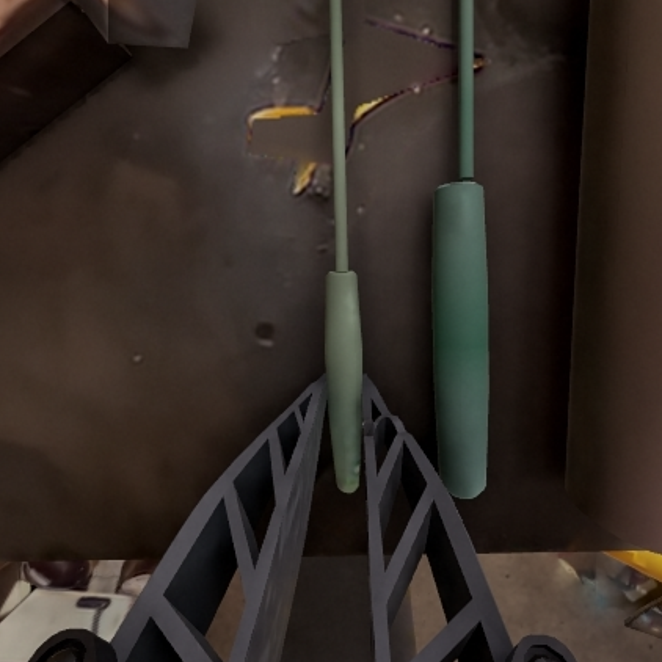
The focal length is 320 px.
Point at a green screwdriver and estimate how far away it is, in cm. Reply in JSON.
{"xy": [452, 311], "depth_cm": 8.7}
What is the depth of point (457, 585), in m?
0.052
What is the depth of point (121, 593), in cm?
74.4
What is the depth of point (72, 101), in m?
0.097
